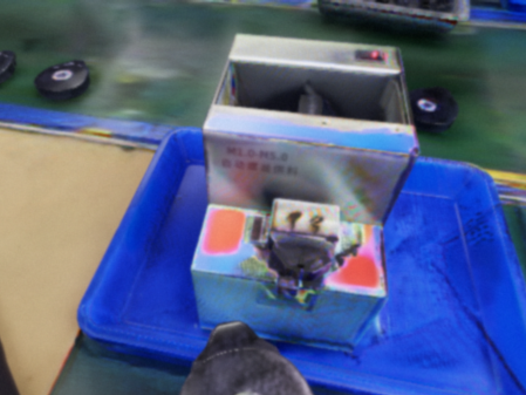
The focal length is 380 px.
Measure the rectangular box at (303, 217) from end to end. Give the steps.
Real size ~ 22.8 cm
Endpoints: (293, 343), (319, 40)
Size in pixels = sqrt((319 - 293)**2 + (343 - 40)**2) = 304 px
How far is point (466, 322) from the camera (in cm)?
31.4
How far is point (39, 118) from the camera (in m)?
0.48
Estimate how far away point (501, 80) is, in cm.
54.4
